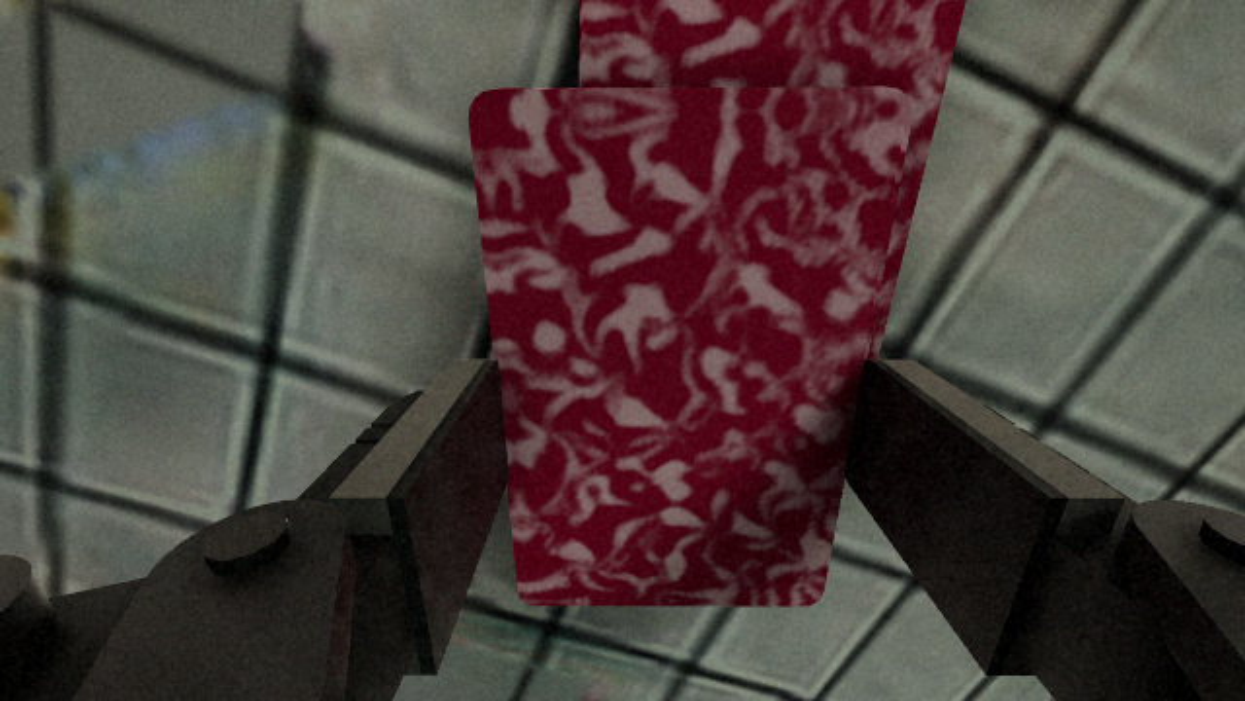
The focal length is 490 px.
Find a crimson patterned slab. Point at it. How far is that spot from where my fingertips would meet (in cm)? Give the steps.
Where the fingertips would meet: pixel (679, 421), depth ≈ 7.9 cm
Crimson patterned slab: pixel (734, 277), depth ≈ 7.1 cm
Forward = object depth - fingertip depth = 7.1 - 7.9 = -0.8 cm
Right of the fingertips ≈ 0.7 cm
Down from the fingertips ≈ -2.2 cm
Straight-line distance = √(forward² + right² + down²) = √((-0.8)² + 0.7² + (-2.2)²) = 2.4 cm
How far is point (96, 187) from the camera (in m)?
0.085
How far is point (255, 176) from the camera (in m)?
0.085
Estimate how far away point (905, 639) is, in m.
0.126
